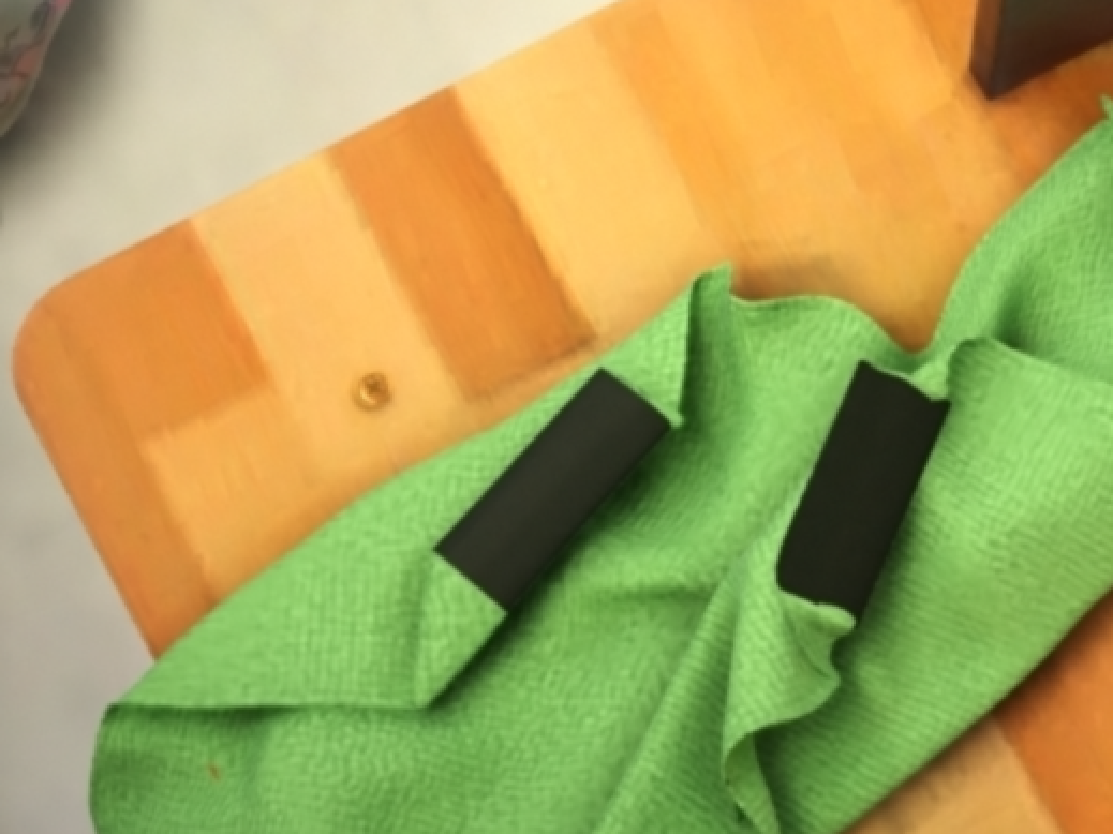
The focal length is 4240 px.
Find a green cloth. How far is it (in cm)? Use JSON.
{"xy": [655, 631], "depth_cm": 81.7}
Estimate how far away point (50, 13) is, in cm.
145.4
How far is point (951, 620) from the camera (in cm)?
80.8
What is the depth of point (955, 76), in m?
0.87
